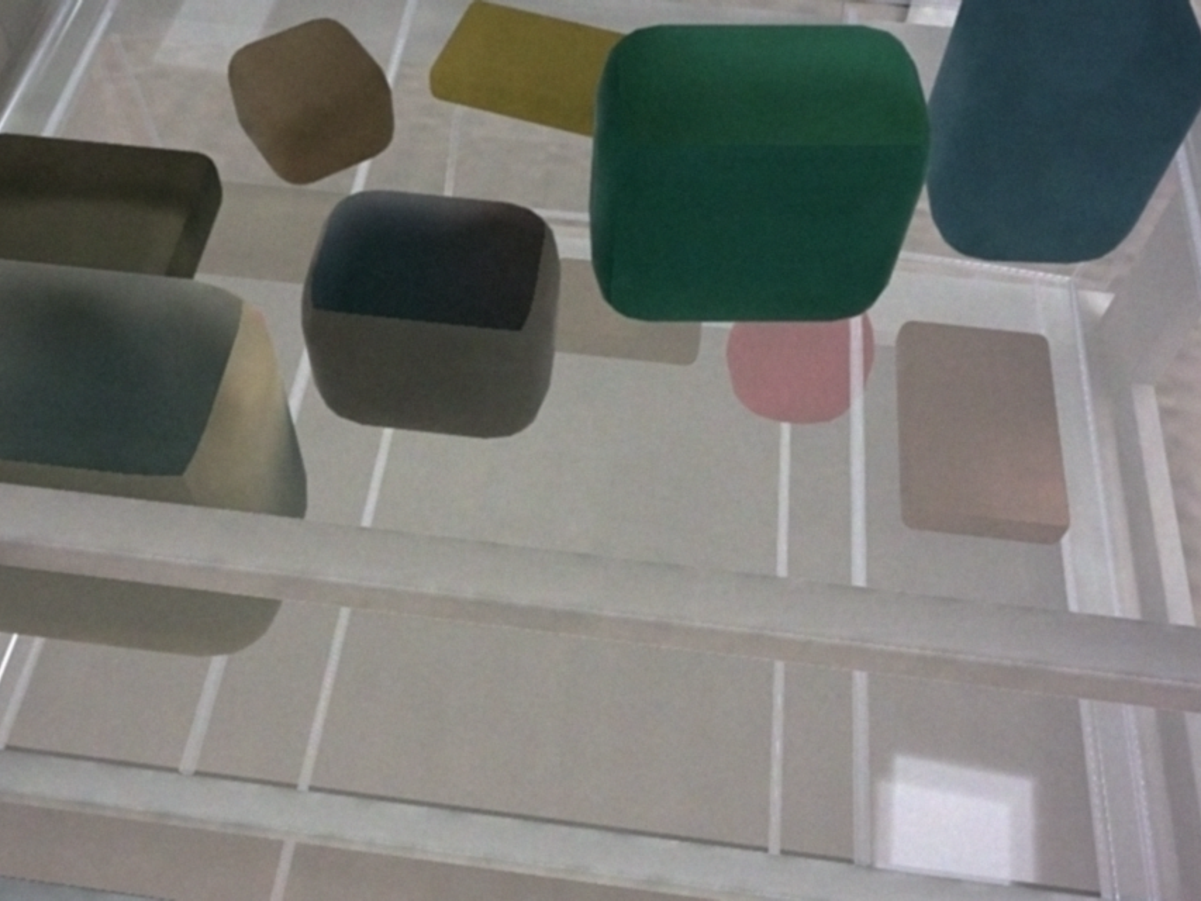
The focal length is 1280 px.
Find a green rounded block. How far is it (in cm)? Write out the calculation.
Location: (692, 156)
Edge pixels: (591, 173), (927, 173)
Size in the image = 927 - 591 = 336 px
Physical size ~ 3.9 cm
Distance from the camera = focal length * physical size / size in the image = 1280 * 3.9 / 336 = 14.9 cm
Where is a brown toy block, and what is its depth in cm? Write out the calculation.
Location: (285, 99)
Edge pixels: (242, 129), (382, 70)
Size in the image = sqrt((382 - 242)**2 + (129 - 70)**2) = 152 px
Physical size ~ 2.3 cm
Distance from the camera = focal length * physical size / size in the image = 1280 * 2.3 / 152 = 19.4 cm
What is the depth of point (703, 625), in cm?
8.7
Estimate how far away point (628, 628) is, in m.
0.09
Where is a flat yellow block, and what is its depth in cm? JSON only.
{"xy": [499, 38], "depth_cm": 19.9}
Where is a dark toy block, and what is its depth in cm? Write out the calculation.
Location: (461, 279)
Edge pixels: (301, 300), (558, 326)
Size in the image = sqrt((558 - 301)**2 + (326 - 300)**2) = 258 px
Physical size ~ 3.0 cm
Distance from the camera = focal length * physical size / size in the image = 1280 * 3.0 / 258 = 14.9 cm
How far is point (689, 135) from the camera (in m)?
0.15
